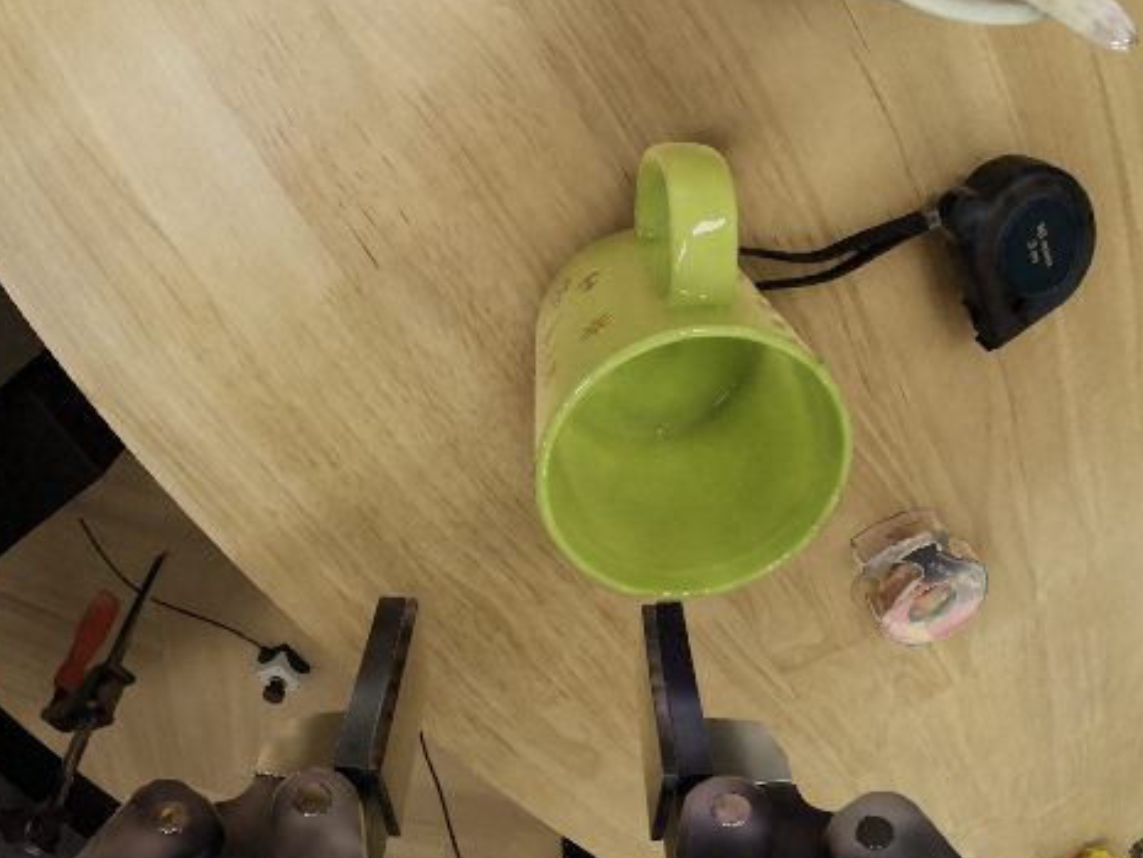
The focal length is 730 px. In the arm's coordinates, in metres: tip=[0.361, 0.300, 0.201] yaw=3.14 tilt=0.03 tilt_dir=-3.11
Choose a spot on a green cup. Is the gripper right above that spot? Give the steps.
Green cup: at (628, 463)
Spot straight below the gripper: (530, 315)
Offset right in the image ≈ 0.034 m
Offset up in the image ≈ -0.047 m
Image right, in the arm's axes = (cos(yaw), sin(yaw)) = (cos(3.14), sin(3.14)) = (-1.000, 0.002)
Image up, in the arm's axes = (-sin(yaw), cos(yaw)) = (-0.002, -1.000)
Move = offset right × image right + offset up × image up = 0.034 × (-1.000, 0.002) + (-0.047) × (-0.002, -1.000) = (-0.034, 0.047) m
Goal = tip + move = (0.361, 0.300) + (-0.034, 0.047) = (0.327, 0.347) m
Distance to move = √((-0.034)² + 0.047²) = 0.058 m
Lined up (within 0.02 m)? 0.058 ≥ 0.02, so no
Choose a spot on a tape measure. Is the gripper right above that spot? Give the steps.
Tape measure: at (1011, 274)
Spot straight below the gripper: (530, 315)
Offset right in the image ≈ 0.174 m
Offset up in the image ≈ 0.028 m
Image right, in the arm's axes = (cos(yaw), sin(yaw)) = (cos(3.14), sin(3.14)) = (-1.000, 0.002)
Image up, in the arm's axes = (-sin(yaw), cos(yaw)) = (-0.002, -1.000)
Move = offset right × image right + offset up × image up = 0.174 × (-1.000, 0.002) + 0.028 × (-0.002, -1.000) = (-0.174, -0.028) m
Goal = tip + move = (0.361, 0.300) + (-0.174, -0.028) = (0.187, 0.272) m
Distance to move = √((-0.174)² + (-0.028)²) = 0.176 m
Lined up (within 0.02 m)? 0.176 ≥ 0.02, so no
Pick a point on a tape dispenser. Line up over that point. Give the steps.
Tape dispenser: at (962, 578)
Spot straight below the gripper: (530, 315)
Offset right in the image ≈ 0.208 m
Offset up in the image ≈ -0.134 m
Image right, in the arm's axes = (cos(yaw), sin(yaw)) = (cos(3.14), sin(3.14)) = (-1.000, 0.002)
Image up, in the arm's axes = (-sin(yaw), cos(yaw)) = (-0.002, -1.000)
Move = offset right × image right + offset up × image up = 0.208 × (-1.000, 0.002) + (-0.134) × (-0.002, -1.000) = (-0.208, 0.134) m
Goal = tip + move = (0.361, 0.300) + (-0.208, 0.134) = (0.153, 0.434) m
Distance to move = √((-0.208)² + 0.134²) = 0.247 m
Lined up before the move (within 0.02 m)? 0.247 ≥ 0.02, so no
